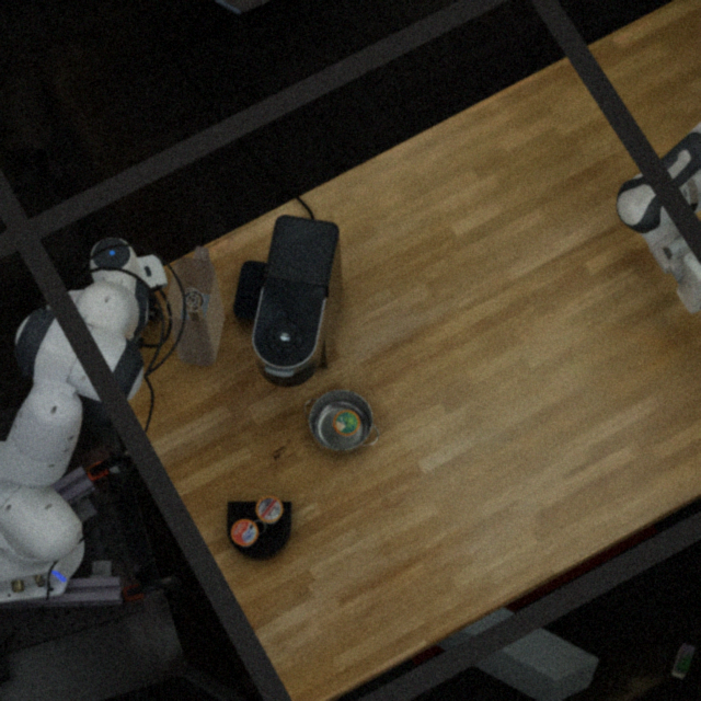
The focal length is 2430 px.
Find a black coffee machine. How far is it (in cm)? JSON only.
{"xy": [302, 333], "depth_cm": 439.0}
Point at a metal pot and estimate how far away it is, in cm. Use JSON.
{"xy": [321, 426], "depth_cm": 465.4}
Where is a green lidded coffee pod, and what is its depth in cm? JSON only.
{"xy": [346, 418], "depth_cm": 461.2}
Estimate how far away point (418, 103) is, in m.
5.68
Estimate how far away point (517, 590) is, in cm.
454.6
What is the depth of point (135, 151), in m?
5.65
